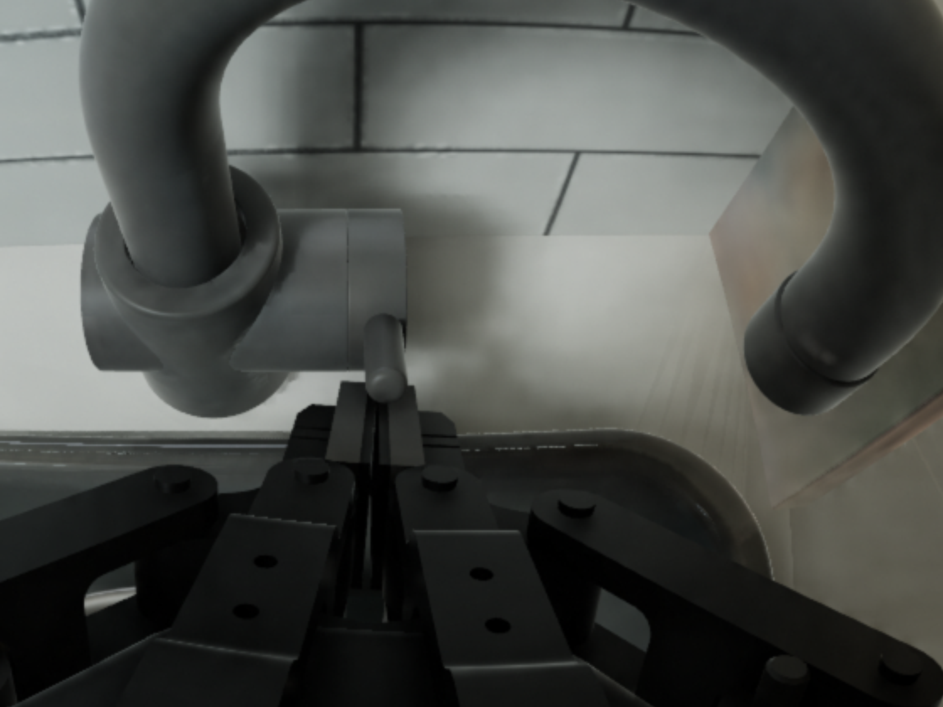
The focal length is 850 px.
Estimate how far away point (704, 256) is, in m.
0.21
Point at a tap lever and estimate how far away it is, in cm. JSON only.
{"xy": [386, 313], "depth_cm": 15.7}
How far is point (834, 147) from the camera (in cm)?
8.0
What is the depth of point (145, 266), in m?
0.14
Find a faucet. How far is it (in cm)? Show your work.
Location: (239, 361)
Edges: (81, 292), (348, 292)
Size in the image = 348 - 81 = 267 px
True size ~ 5.0 cm
Distance from the camera = focal length * true size / size in the image = 850 * 5.0 / 267 = 15.9 cm
